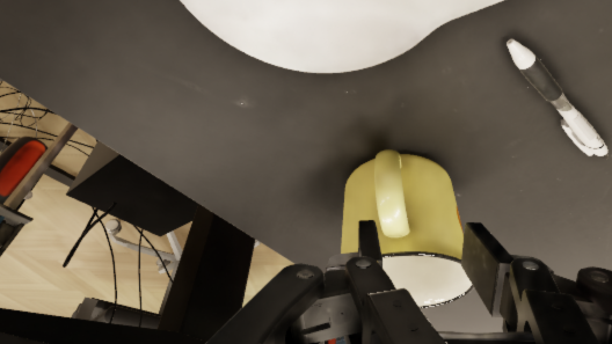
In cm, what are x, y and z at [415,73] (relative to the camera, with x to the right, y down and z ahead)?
(6.9, -6.1, 22.1)

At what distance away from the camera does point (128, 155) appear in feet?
1.03

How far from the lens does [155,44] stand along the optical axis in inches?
8.96

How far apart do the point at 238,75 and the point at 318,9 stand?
0.08 m

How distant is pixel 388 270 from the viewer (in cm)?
30.6

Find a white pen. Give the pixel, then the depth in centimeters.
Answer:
(576, 124), 22.5 centimeters

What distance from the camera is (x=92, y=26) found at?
0.22 meters

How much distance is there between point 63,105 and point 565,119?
13.17 inches

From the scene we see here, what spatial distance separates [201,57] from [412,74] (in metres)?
0.13

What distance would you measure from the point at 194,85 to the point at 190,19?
0.05m

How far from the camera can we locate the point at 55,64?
248 mm

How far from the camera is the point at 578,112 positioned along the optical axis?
222 mm

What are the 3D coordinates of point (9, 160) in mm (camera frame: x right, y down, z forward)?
(-245, -12, 354)

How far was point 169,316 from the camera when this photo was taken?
0.47 metres

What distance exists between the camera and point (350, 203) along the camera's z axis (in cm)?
27.6
